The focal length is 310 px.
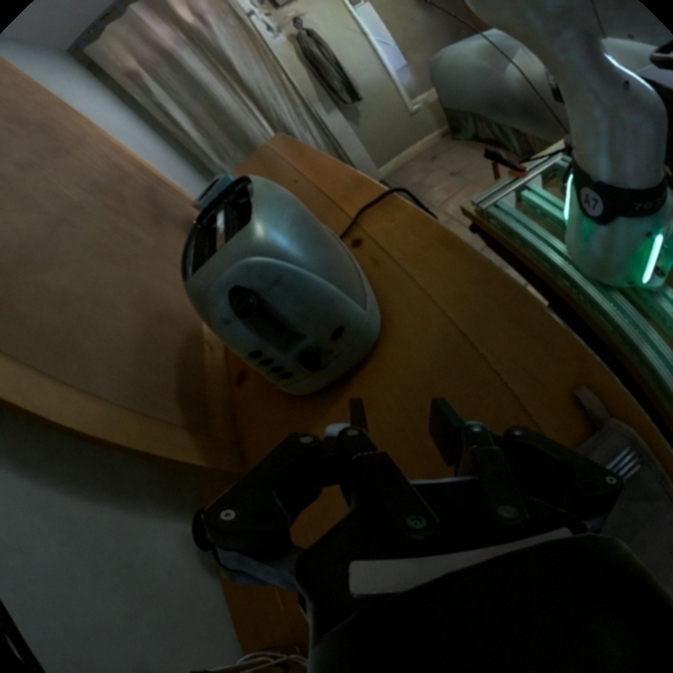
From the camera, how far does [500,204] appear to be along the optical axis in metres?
0.455

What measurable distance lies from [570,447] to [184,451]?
1.251 feet

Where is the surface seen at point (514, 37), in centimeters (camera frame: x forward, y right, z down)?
(15.3, 16.1, -27.0)

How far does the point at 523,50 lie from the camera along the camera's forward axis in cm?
86.1

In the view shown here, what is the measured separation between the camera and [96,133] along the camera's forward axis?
575 mm

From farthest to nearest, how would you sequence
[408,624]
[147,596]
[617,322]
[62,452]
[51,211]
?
1. [51,211]
2. [617,322]
3. [62,452]
4. [147,596]
5. [408,624]

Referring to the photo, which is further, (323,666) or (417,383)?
(417,383)

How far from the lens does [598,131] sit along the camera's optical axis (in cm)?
16.3

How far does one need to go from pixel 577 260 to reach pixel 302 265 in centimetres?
35.0

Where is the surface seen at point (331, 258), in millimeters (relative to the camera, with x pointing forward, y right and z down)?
(301, -5, -76)

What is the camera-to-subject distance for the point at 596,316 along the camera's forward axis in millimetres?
316

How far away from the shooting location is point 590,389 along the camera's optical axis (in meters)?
0.198

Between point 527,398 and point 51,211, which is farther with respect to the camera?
point 51,211

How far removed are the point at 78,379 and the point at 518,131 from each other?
2.110m

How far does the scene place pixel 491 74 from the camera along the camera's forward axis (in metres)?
1.109

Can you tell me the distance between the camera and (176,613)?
0.741ft

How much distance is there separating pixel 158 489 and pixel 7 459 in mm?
212
